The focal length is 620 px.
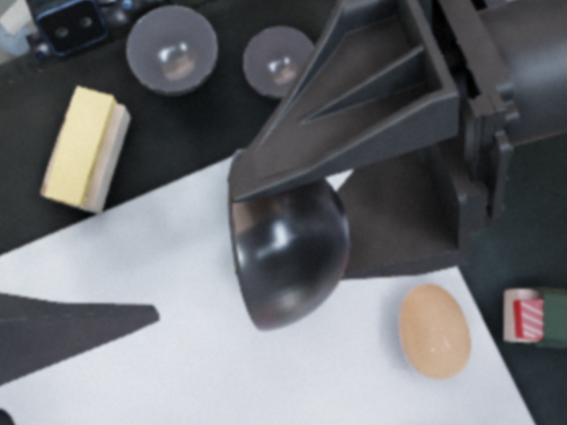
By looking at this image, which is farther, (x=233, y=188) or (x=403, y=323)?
(x=403, y=323)

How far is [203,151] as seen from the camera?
443mm

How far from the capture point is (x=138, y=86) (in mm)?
450

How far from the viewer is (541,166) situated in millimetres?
453

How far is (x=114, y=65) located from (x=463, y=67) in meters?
0.292

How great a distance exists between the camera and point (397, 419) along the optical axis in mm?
409

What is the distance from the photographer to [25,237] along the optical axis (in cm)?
42.6

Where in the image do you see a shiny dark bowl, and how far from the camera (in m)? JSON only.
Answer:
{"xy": [283, 281], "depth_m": 0.218}

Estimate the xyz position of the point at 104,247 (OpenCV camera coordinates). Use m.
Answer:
(-0.125, 0.024, 0.420)

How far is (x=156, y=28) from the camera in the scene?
1.445 ft

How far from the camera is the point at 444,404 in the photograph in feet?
1.353

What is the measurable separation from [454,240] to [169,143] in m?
0.237

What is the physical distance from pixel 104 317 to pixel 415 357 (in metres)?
0.232

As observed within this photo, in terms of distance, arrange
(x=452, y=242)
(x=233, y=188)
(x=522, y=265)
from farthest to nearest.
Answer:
(x=522, y=265), (x=452, y=242), (x=233, y=188)

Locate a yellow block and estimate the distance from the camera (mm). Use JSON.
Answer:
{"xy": [77, 174], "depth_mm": 401}

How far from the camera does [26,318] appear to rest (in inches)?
7.49

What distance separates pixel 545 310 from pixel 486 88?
228mm

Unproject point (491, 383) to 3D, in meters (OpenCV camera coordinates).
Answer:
(0.136, 0.114, 0.416)
